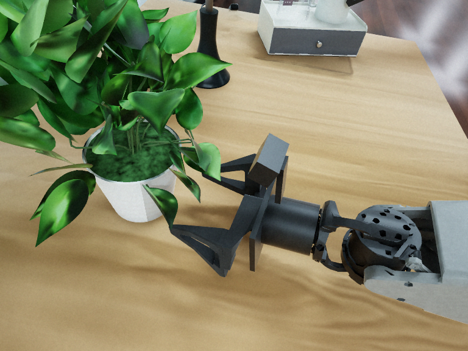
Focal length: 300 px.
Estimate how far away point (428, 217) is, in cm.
31.7
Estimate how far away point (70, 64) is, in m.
0.180
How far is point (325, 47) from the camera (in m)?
0.743
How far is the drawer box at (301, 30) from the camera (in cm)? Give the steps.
Physical span: about 26.3 cm
Edge pixels: (257, 26), (364, 37)
Span in the image = sqrt((364 - 257)^2 + (37 - 26)^2) = 108 px
Distance from the camera = focal length * physical span / span in the image = 300 * 26.3 / 108 = 73.1 cm
